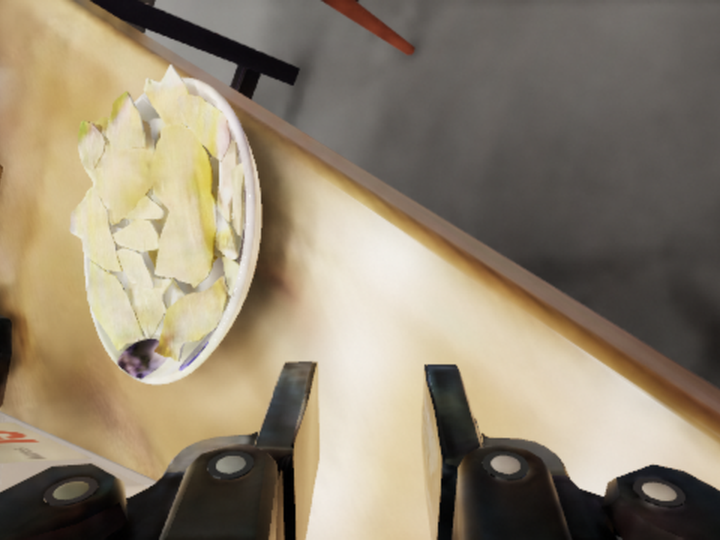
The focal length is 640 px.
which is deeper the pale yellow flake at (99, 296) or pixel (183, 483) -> the pale yellow flake at (99, 296)
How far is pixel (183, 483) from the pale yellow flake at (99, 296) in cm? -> about 25.7 cm
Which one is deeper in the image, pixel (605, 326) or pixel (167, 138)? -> pixel (167, 138)
